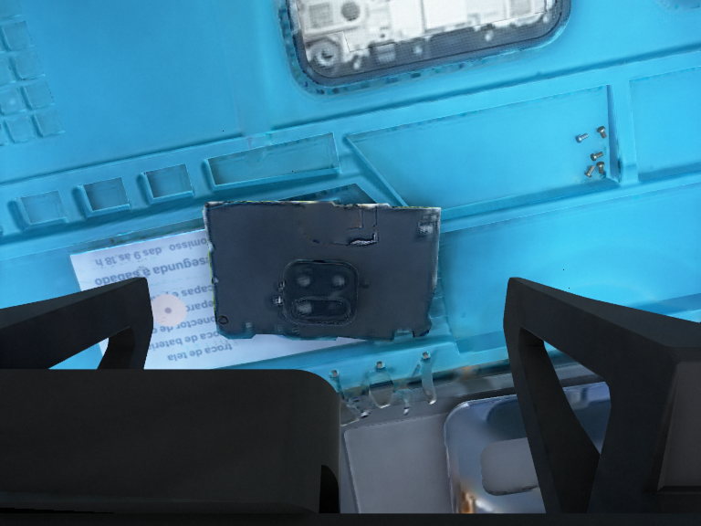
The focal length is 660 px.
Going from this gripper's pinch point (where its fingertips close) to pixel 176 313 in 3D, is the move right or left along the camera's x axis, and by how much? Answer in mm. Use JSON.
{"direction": "left", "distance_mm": 50}

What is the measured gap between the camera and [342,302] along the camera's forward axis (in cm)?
20.4

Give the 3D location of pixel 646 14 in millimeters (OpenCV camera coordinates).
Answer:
(82, -69, 184)

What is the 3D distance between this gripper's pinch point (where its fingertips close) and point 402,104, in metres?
0.064

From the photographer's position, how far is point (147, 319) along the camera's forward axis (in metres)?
0.162

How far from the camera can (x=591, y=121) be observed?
0.640 ft

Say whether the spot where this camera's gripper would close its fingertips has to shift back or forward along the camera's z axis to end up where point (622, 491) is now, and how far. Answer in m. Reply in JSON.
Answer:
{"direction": "back", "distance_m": 0.064}

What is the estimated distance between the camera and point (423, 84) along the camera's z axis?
0.619ft

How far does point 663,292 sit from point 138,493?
19.6 cm

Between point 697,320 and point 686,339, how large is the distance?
0.135 metres

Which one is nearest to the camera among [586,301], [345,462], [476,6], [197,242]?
[586,301]

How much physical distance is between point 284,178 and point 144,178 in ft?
0.133

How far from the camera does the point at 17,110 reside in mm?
187

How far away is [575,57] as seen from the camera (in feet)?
0.616

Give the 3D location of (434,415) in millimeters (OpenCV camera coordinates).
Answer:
(27, 50, 218)

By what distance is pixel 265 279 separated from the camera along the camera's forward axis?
20.3cm

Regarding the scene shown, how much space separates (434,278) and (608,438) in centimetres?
10.0

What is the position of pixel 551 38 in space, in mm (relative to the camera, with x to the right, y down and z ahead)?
(54, -61, 180)

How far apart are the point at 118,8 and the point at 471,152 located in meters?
0.106

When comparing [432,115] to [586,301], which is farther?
[432,115]

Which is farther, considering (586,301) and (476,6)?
(476,6)

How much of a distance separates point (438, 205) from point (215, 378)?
132mm

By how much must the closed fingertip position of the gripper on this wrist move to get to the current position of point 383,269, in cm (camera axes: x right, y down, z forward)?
(1.6, -0.7, 3.6)

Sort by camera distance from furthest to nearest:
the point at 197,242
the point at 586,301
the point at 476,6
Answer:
the point at 197,242, the point at 476,6, the point at 586,301

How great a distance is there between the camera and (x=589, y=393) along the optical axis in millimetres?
214

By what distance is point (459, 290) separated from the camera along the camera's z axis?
0.704 feet

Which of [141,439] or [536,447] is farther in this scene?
[536,447]
